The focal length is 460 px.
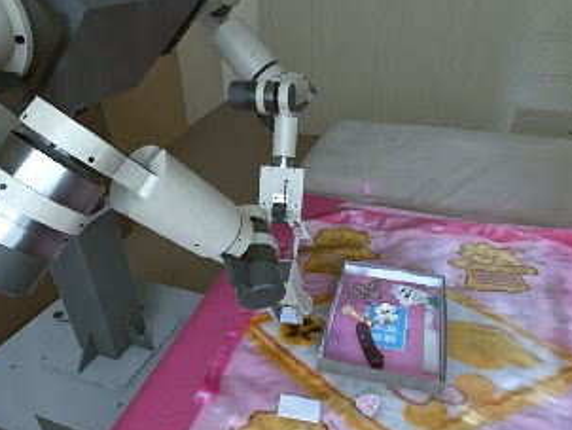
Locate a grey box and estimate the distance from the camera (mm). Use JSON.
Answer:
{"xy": [347, 266], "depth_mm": 1098}

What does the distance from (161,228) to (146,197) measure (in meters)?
0.042

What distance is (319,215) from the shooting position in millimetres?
1365

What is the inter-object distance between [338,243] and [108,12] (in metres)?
0.780

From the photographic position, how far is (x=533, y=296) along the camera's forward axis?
1.017m

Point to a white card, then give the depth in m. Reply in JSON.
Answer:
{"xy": [303, 413], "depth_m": 0.764}

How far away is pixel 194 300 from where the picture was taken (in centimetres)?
136.5

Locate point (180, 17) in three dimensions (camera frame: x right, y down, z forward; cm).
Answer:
(-18.4, -34.7, 84.3)

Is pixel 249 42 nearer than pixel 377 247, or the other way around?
pixel 249 42

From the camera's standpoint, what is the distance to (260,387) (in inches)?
32.74

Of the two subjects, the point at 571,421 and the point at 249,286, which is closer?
the point at 249,286

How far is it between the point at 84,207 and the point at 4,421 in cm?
106.2

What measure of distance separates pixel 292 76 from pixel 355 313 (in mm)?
513

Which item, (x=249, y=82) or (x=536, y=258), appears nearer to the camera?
(x=249, y=82)

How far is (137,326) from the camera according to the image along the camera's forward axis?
1.214 meters

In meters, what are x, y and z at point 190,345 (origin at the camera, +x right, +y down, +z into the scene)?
(-0.193, 0.266, 0.930)

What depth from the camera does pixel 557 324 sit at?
936 millimetres

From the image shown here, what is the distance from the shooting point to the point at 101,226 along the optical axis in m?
1.035

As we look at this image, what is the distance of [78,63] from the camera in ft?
2.297
